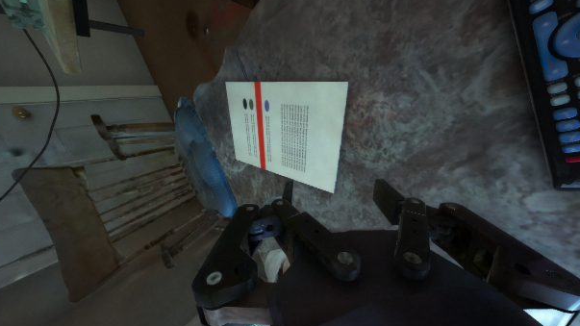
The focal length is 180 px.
<question>The rocking chair @ column 99, row 257 closer than 20 inches to the lens? Yes or no?</question>
<answer>No.</answer>
<question>How far away does the spot at column 316, row 289 sit from the point where this was shot?</question>
<answer>Roughly 2.5 inches.</answer>
<question>Could you estimate how far the spot at column 222, row 316 is from the camera?</question>
<answer>The depth is 2.6 inches.</answer>
